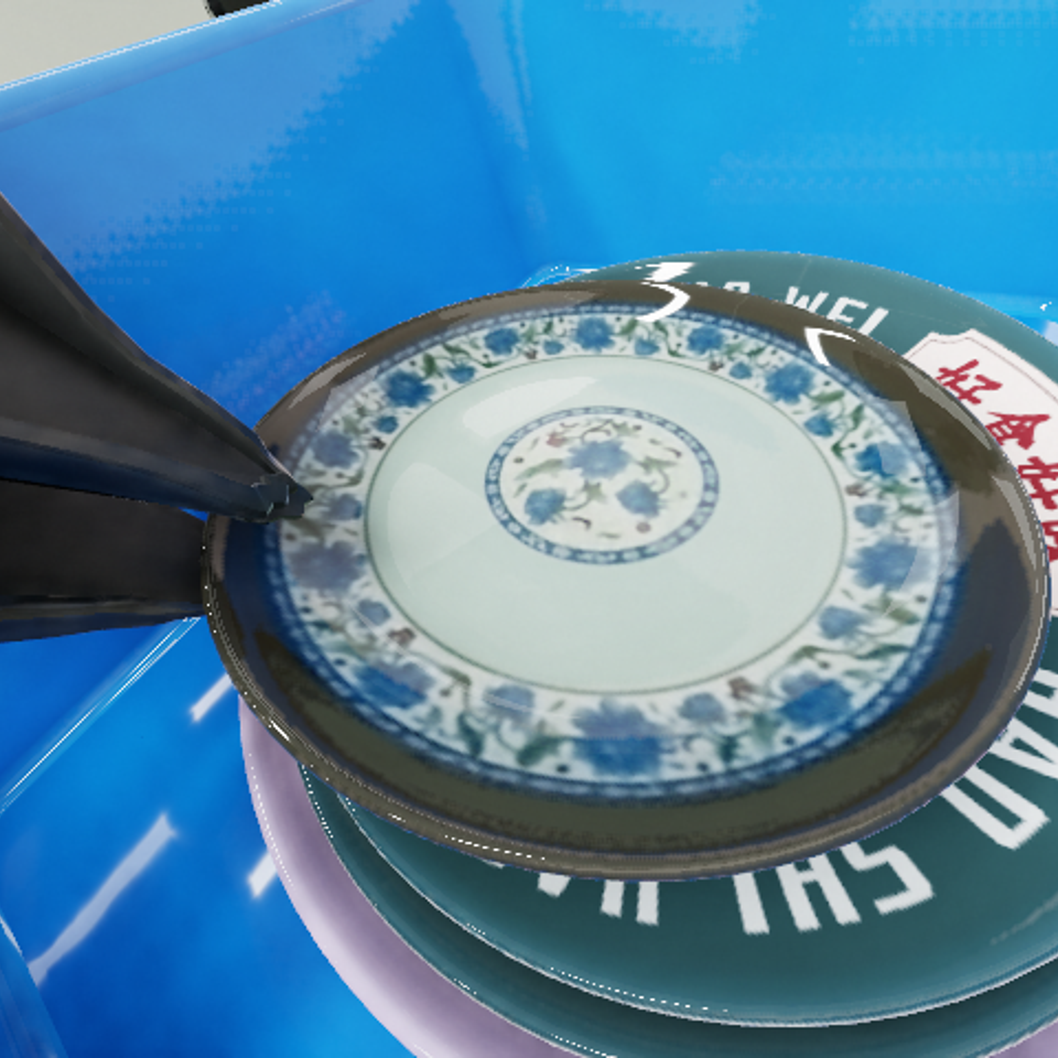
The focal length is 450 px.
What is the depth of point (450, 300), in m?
0.219
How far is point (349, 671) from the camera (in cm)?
6.7
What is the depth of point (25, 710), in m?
0.133
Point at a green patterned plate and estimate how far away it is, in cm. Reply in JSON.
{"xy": [450, 655], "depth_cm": 7.4}
